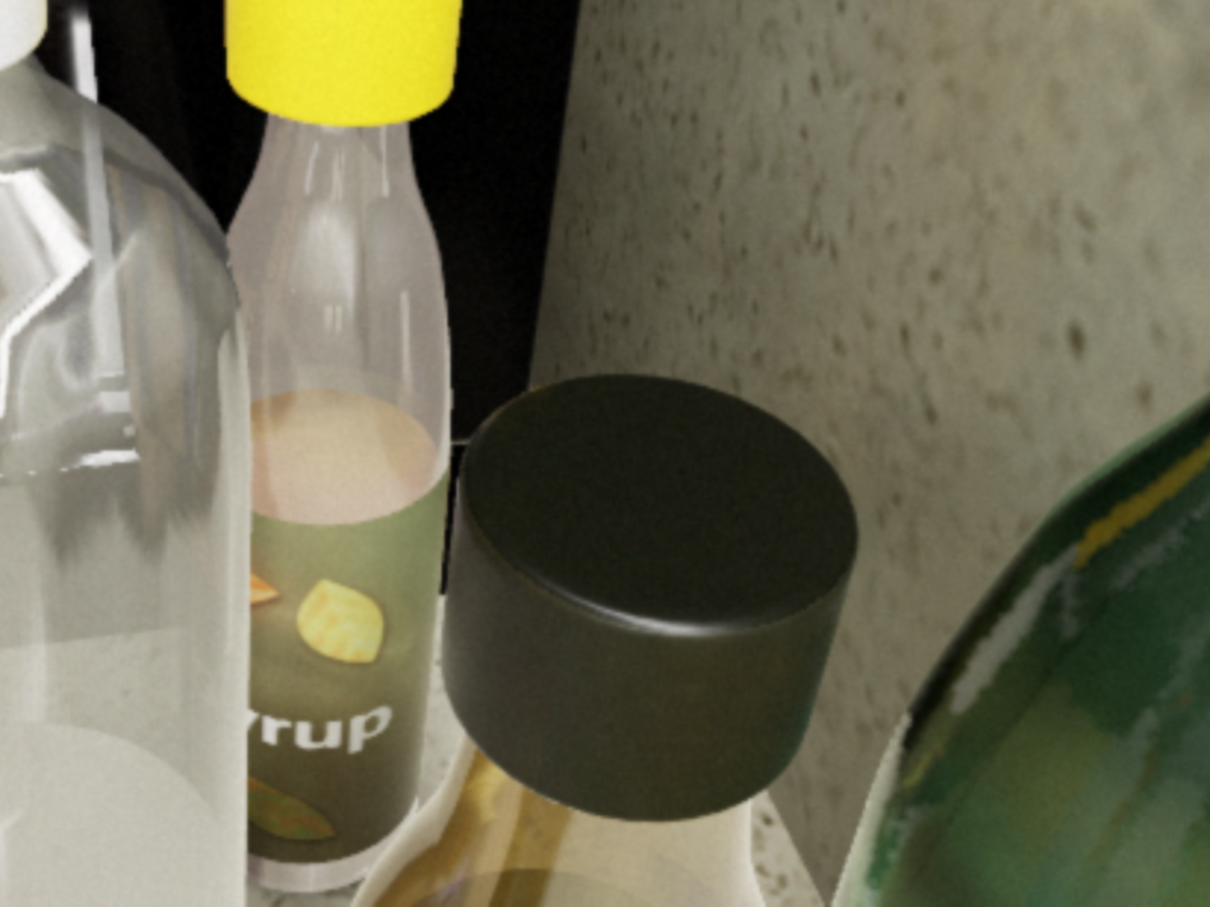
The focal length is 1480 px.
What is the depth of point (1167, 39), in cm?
20.1
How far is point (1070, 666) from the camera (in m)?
0.122
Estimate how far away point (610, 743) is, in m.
0.109
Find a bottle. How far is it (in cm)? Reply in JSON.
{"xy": [578, 563], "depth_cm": 10.7}
